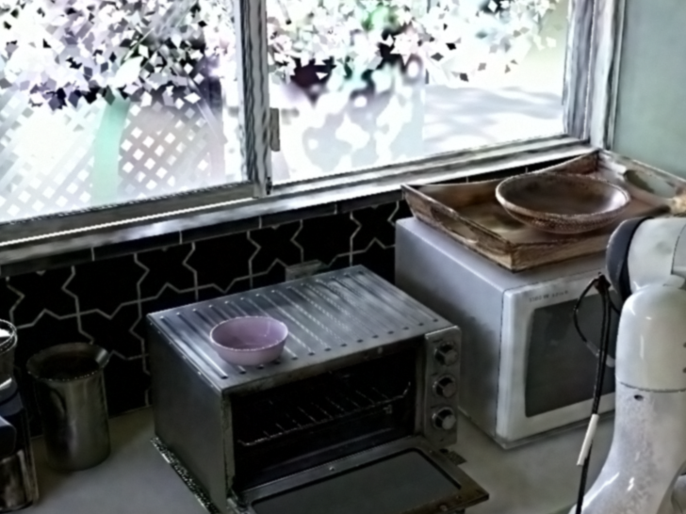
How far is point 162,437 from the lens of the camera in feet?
6.105

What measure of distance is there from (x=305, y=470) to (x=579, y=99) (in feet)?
3.862

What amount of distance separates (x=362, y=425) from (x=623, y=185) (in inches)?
30.71

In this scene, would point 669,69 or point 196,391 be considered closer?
point 196,391

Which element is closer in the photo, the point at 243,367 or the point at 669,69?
the point at 243,367

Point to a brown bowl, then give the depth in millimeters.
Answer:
[591, 198], 2067 millimeters

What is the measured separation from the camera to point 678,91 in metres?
2.177

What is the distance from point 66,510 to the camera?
5.718 feet

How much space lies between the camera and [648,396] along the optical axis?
1218 mm

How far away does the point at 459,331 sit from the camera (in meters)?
1.750

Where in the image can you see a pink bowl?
[237, 345]

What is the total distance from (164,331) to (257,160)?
0.438 metres

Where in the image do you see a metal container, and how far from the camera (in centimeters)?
(81, 367), 187.9 centimeters

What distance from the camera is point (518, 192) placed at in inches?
81.73

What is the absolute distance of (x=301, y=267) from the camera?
6.817 ft

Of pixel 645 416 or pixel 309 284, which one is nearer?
pixel 645 416

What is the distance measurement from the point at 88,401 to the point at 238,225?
41.4 cm

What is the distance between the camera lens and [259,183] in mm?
2064

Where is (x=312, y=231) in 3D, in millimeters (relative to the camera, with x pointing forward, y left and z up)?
(2080, 58, 50)

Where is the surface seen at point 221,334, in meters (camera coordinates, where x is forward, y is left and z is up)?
(1.677, 0.184, -0.119)
